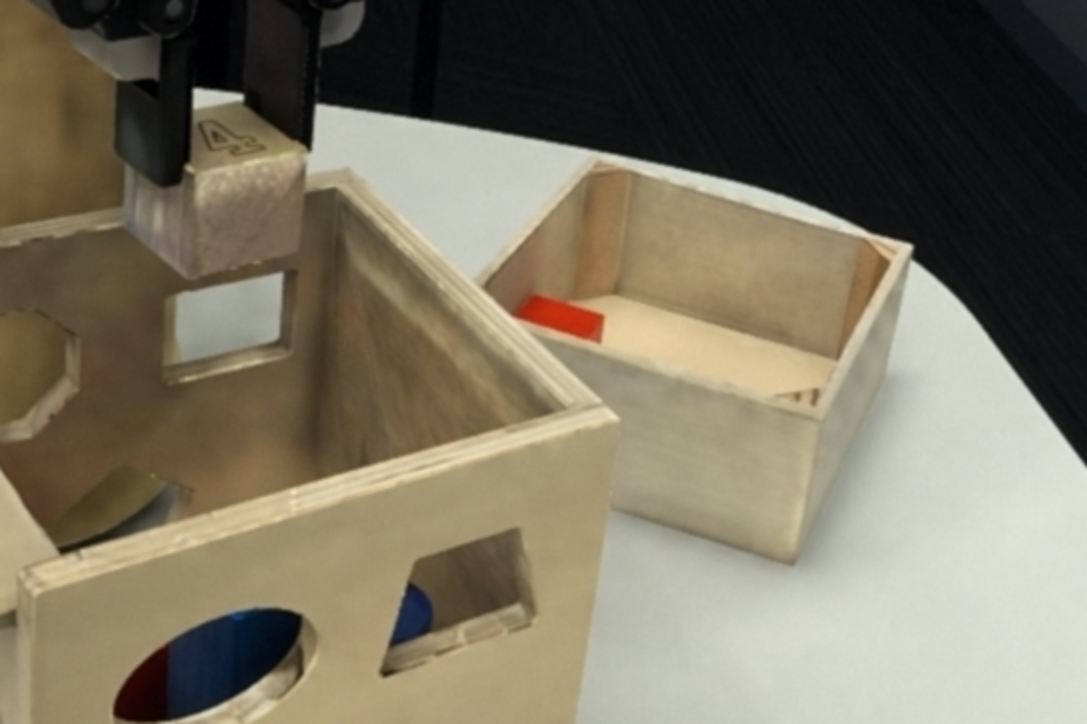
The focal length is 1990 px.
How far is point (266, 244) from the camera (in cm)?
46.0
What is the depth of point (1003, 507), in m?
0.715
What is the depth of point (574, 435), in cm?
46.8
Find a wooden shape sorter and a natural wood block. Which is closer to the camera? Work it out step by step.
Wooden shape sorter: at (419, 393), depth: about 53.5 cm
Natural wood block: at (238, 222), depth: about 45.1 cm
Compare the depths: 45.1 < 53.5
Answer: natural wood block
